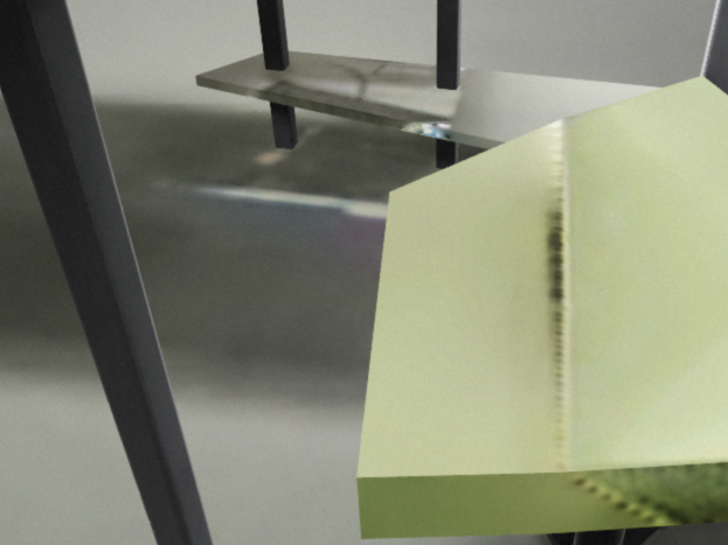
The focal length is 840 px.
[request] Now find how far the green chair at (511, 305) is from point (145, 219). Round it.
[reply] 109 centimeters
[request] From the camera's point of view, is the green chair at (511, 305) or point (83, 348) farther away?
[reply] point (83, 348)
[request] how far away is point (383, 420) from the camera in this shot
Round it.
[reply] 52 centimeters
